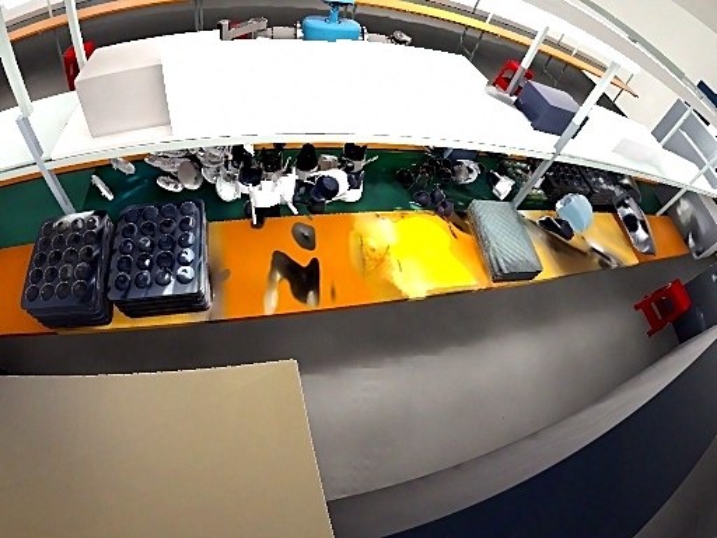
Work out how far the point at (322,320) is from the camera's viewpoint. Measure in cm. Leave out the unit. Answer: 195.2
Judging by depth only, is the point at (217,223) nearer to the viewer than the point at (499,187)? (yes/no) Answer: Yes
Range to the point at (249,119)? Measure in cm. Leave out the unit. Answer: 89.0
How far from the camera would you say the point at (321,521) is? Measure in cm. Leave out the unit. Answer: 62.5
The point at (216,377) is how far from the camera? Measure in cm. Leave out the unit. Answer: 74.5
What's the depth of the point at (297,460) in this frame? Measure in cm. Leave out the unit. Answer: 69.0
Straight-line distance, the point at (217,223) to the point at (249,119)? Measure in cm. Leave out the unit. Answer: 49.6
